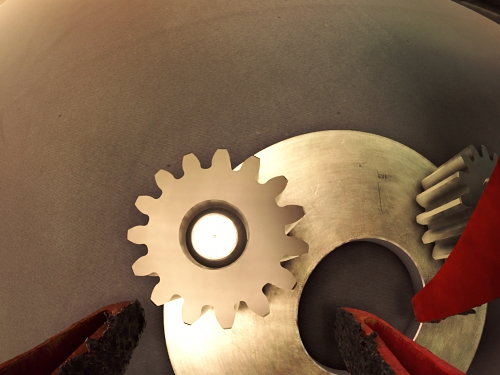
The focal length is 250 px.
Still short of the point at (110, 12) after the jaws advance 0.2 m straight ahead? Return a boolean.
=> false
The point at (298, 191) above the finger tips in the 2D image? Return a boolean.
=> true
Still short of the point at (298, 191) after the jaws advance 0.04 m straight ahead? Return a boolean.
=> false
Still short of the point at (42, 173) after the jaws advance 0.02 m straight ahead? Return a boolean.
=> true
